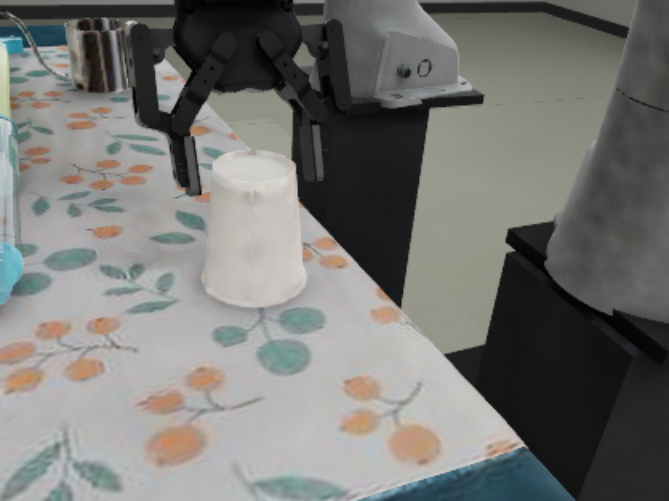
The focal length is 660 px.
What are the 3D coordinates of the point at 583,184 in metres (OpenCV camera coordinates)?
(0.181, -0.048, 0.479)

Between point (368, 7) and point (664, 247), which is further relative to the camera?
point (368, 7)

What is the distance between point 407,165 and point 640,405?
20.02 inches

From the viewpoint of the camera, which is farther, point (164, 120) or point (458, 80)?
point (458, 80)

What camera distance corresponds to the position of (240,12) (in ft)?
1.36

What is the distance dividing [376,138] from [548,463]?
479 millimetres

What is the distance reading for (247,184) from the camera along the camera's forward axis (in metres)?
0.41

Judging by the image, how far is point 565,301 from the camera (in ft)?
1.58

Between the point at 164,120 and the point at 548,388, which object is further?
the point at 548,388

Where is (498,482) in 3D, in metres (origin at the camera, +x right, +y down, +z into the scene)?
(0.083, 0.118, 0.331)

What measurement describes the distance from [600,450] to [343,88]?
319 mm

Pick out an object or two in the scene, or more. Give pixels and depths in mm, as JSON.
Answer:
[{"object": "white cup", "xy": [264, 274], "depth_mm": 437}]

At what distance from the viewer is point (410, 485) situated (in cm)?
32.5

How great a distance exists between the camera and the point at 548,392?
0.52 meters

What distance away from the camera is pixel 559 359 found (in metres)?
0.50

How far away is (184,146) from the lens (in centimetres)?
41.2

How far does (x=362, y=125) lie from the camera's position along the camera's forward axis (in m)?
0.85

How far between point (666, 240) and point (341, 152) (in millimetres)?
489
